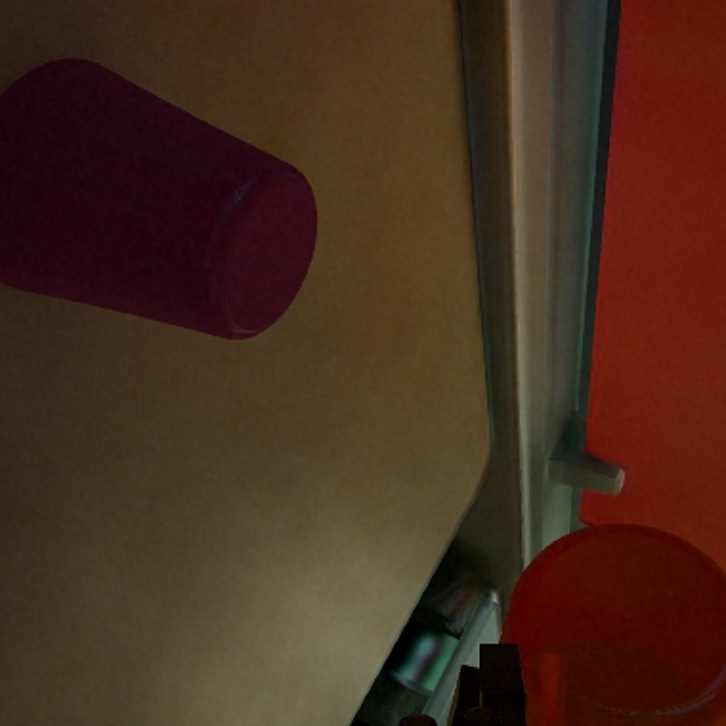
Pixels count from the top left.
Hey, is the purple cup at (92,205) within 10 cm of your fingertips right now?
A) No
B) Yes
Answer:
A) No
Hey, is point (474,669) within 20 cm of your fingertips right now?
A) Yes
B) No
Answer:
A) Yes
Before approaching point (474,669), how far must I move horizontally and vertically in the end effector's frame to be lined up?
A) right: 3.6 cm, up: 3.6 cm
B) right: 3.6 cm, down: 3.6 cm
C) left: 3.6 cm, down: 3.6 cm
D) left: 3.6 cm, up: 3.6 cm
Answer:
C) left: 3.6 cm, down: 3.6 cm
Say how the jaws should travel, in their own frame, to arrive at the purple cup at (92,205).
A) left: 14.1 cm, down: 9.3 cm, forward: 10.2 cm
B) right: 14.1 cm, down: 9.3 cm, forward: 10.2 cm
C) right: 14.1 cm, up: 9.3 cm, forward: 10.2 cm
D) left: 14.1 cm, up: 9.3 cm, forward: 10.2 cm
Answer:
D) left: 14.1 cm, up: 9.3 cm, forward: 10.2 cm
